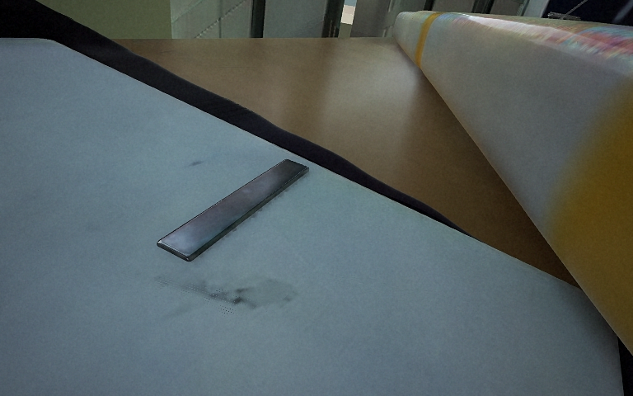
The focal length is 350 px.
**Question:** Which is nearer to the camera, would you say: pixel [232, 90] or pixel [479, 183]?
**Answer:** Pixel [479, 183].

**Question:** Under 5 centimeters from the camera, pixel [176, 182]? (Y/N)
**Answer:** N.

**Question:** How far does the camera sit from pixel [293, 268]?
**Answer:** 7.9 centimeters.

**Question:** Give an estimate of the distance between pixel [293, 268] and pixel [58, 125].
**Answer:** 9.9 centimeters.

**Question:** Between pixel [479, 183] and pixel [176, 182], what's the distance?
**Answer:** 16.4 centimeters.

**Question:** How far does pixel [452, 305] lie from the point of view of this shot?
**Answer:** 7.7 centimeters.

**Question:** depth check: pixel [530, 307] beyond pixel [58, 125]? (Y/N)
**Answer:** N.

